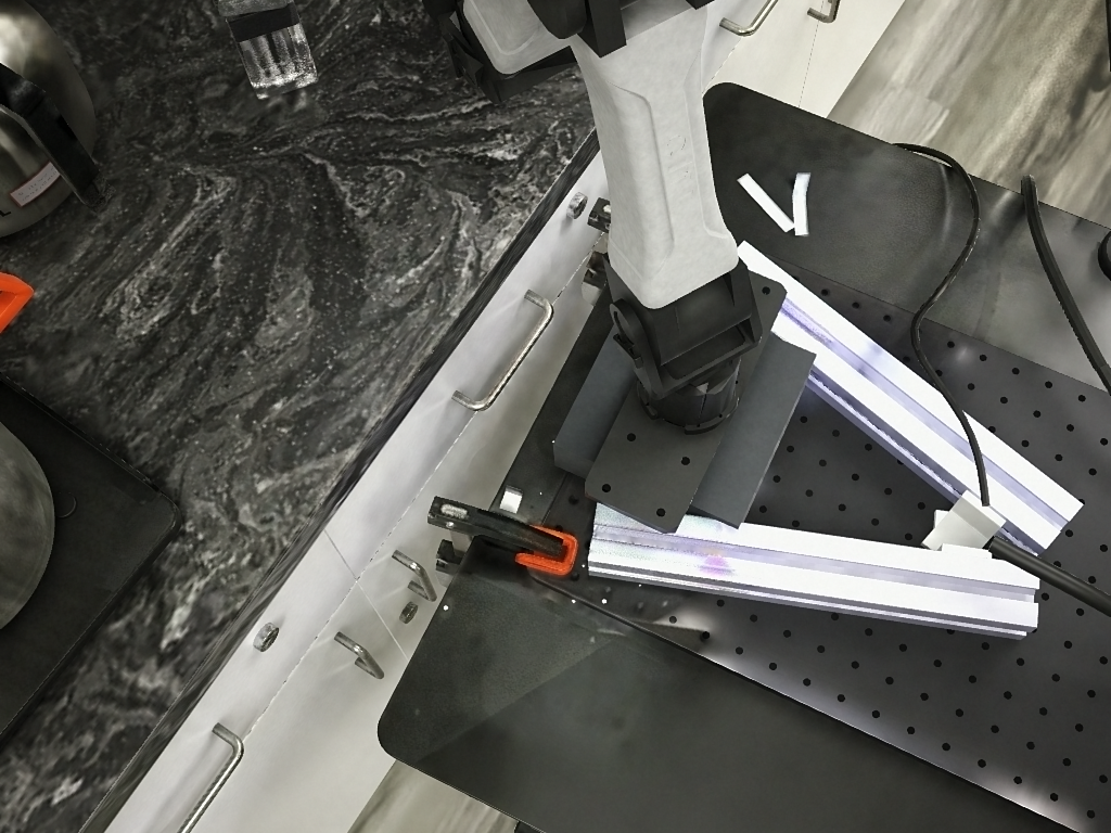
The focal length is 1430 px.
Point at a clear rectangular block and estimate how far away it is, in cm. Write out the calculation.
Pixel: (283, 41)
Endpoints: (241, 59), (305, 37)
Apparent size = √((305 − 241)² + (59 − 37)²) = 68 px
Physical size ≈ 4.7 cm
Depth = focal length × physical size ÷ apparent size = 1430 × 4.7 ÷ 68 = 98.8 cm
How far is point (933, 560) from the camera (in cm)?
95.9
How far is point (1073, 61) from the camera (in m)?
2.033
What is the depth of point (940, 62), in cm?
203.9
